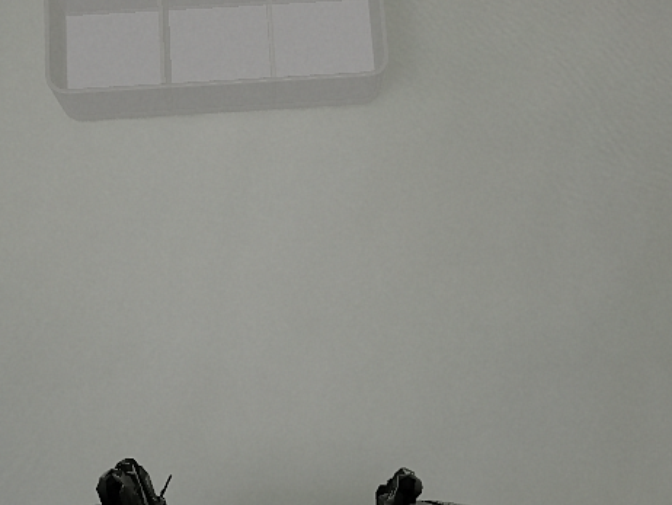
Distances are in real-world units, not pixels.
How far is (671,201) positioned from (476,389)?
6.7cm

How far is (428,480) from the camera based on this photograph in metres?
0.23

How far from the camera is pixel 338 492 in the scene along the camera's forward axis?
227 millimetres

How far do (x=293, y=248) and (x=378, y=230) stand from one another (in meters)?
0.02

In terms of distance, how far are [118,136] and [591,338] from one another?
0.12 m

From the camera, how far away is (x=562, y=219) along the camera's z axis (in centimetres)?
24.5

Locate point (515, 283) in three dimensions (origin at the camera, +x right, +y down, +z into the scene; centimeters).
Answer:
(4.3, 0.7, 24.0)

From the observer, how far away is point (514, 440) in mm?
232

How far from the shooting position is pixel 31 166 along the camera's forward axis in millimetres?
241

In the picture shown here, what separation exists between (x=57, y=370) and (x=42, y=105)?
0.07 meters

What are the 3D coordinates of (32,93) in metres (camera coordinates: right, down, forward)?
(-0.075, -0.039, 0.245)

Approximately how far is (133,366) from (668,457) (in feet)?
0.41

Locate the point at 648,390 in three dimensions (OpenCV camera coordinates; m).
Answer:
(0.072, 0.032, 0.236)

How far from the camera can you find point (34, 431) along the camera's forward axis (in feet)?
0.74

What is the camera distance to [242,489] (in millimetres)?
226

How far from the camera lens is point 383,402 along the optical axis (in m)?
0.23

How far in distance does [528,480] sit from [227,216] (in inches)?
3.67

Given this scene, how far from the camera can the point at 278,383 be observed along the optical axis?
23.2 cm
